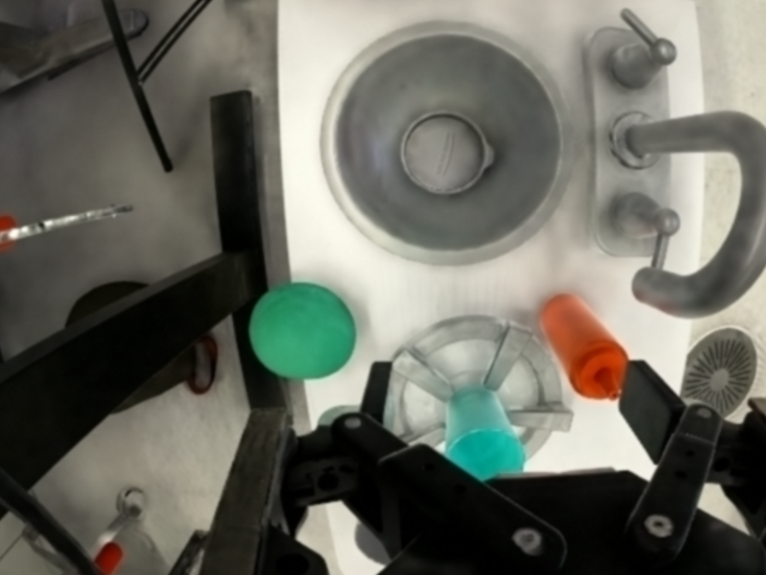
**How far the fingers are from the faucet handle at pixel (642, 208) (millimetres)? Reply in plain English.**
Measured at the fingertips, my distance to the faucet handle at pixel (642, 208) is 148 millimetres.

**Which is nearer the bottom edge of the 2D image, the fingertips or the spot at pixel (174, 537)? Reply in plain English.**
The spot at pixel (174, 537) is nearer the bottom of the 2D image than the fingertips.

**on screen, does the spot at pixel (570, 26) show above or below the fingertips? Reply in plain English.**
In the picture, the spot at pixel (570, 26) is above the fingertips.

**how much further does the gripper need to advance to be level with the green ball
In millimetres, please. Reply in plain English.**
Along where the gripper points, the separation between its tips and the green ball is 77 millimetres.

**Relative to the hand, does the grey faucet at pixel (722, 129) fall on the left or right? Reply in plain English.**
To reach the grey faucet at pixel (722, 129), the hand has to go right.

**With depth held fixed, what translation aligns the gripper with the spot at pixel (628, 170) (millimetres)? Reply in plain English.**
To line the gripper up with the spot at pixel (628, 170), it should move 99 millimetres to the right and 78 millimetres up.

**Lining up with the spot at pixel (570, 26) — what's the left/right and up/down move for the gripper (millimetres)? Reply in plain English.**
The horizontal and vertical correction to target the spot at pixel (570, 26) is 64 millimetres to the right and 177 millimetres up.

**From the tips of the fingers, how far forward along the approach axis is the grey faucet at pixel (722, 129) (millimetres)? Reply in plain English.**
The fingertips would draw level with the grey faucet at pixel (722, 129) after a forward move of 16 millimetres.

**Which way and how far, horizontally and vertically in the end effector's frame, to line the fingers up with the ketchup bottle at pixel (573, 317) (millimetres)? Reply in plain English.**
Aligning the claw with the ketchup bottle at pixel (573, 317) in the gripper's own frame takes 56 millimetres to the right and 11 millimetres down.

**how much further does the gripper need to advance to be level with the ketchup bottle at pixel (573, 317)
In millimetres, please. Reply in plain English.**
The along-axis distance from the fingertips to the ketchup bottle at pixel (573, 317) works out to 92 millimetres.

